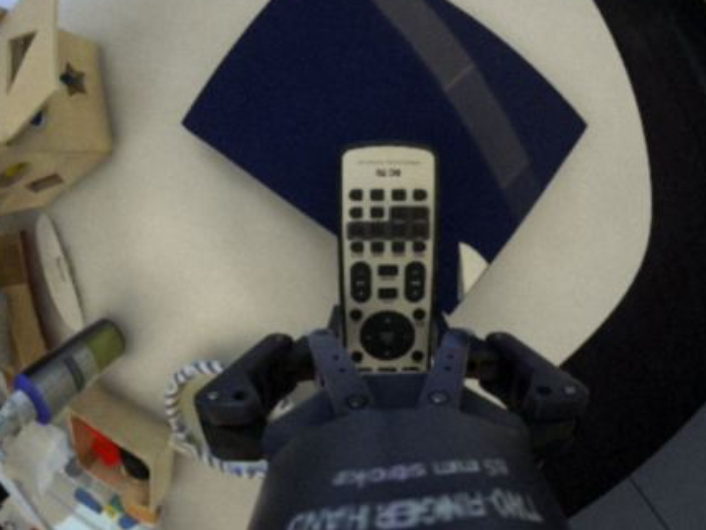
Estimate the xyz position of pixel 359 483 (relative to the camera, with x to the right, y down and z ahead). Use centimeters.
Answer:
(0.1, 3.4, 4.6)

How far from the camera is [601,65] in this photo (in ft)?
0.715

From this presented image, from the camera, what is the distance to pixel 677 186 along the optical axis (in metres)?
0.897

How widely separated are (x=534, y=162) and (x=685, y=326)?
67.68 inches

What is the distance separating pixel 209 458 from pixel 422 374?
0.307 metres

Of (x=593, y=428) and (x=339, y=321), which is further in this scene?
(x=593, y=428)

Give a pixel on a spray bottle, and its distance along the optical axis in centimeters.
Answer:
(79, 354), 24.1 centimeters

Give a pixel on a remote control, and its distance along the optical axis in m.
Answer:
[402, 231], 0.163 m

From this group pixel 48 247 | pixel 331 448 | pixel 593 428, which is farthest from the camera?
pixel 593 428

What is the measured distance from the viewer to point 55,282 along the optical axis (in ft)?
0.993

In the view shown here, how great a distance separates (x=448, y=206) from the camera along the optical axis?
21.6cm

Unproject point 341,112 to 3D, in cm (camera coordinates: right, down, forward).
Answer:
(-0.8, -9.9, 20.5)

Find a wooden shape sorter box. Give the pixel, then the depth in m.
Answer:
(78,139), 0.214 m

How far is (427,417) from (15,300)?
18.54 inches

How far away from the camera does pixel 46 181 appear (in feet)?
0.792

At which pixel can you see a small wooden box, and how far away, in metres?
(91,402), 0.302 metres

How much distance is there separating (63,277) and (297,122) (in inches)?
13.02

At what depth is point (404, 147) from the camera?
15.5 centimetres

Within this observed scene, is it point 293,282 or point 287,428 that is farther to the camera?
point 293,282

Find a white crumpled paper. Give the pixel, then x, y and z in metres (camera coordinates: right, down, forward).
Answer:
(46, 445), at (-0.417, 0.237, 0.276)

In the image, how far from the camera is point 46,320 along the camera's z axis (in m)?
0.319

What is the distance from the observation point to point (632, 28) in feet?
2.489
